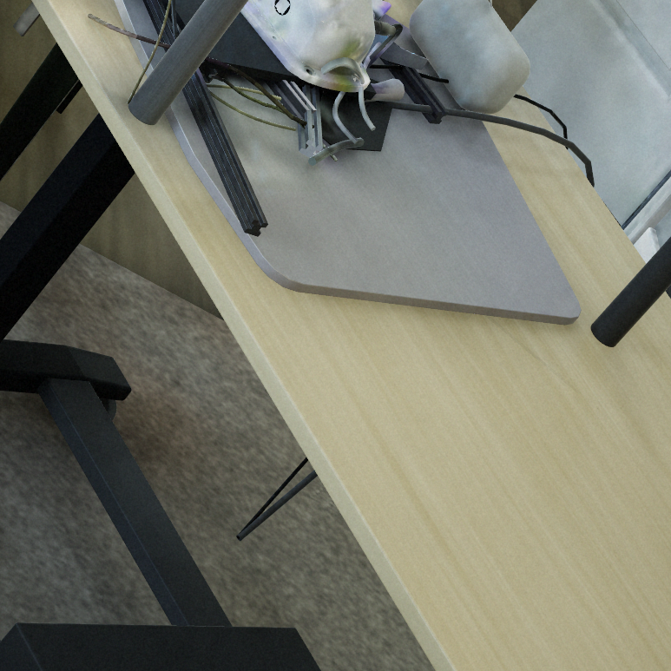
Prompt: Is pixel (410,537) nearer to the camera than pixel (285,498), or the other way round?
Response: Pixel (410,537) sits closer.

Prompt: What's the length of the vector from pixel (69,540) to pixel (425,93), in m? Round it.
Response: Looks like 0.8 meters.

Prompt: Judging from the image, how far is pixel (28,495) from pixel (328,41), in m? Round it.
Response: Somewhere around 0.8 meters.

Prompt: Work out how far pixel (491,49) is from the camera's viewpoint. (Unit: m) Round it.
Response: It's 4.4 meters away.

